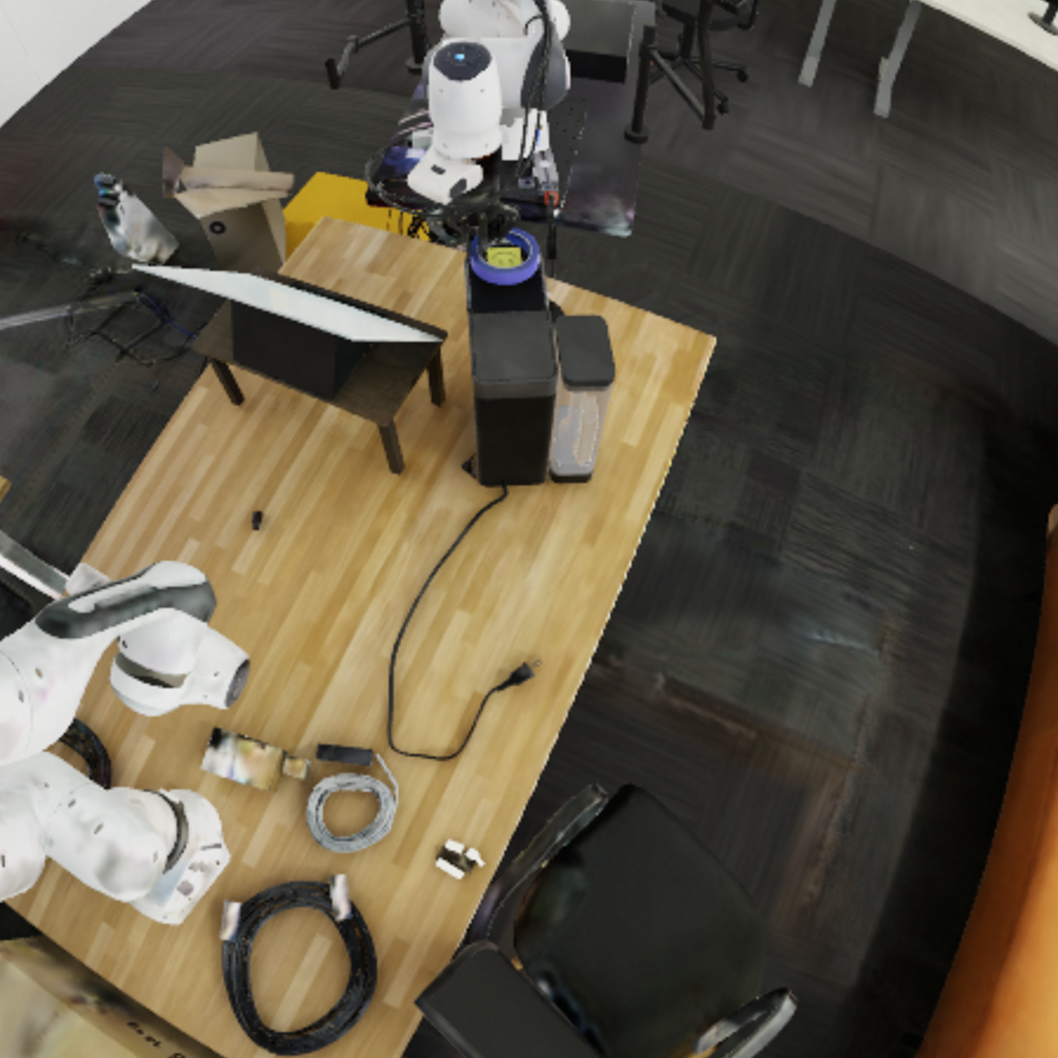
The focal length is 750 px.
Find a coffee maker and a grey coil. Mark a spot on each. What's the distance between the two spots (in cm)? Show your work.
Coffee maker: at (524, 399), depth ≈ 102.3 cm
Grey coil: at (321, 837), depth ≈ 108.4 cm
Offset across the image ≈ 70.8 cm
Depth offset = 108.4 - 102.3 = 6.1 cm
Total distance = sqrt(offset across the image^2 + depth offset^2) = sqrt(70.8^2 + 6.1^2) = 71.1 cm
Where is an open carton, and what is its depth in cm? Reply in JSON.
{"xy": [225, 203], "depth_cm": 200.8}
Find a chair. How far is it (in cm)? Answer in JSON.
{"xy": [689, 960], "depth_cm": 122.8}
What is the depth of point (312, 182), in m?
2.607
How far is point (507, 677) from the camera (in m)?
1.168
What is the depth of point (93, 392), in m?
2.340
